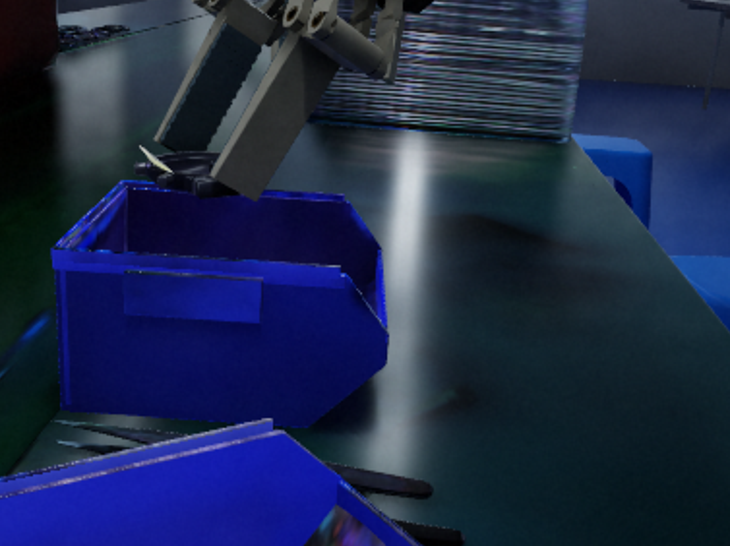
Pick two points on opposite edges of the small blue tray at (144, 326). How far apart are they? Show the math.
Real size ≈ 13.2 cm
Edge pixels: (56, 294), (387, 314)
Size in pixels = √((387 - 56)² + (314 - 294)²) = 332 px
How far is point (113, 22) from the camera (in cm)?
207.1
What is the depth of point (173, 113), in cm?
39.6
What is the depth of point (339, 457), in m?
0.34
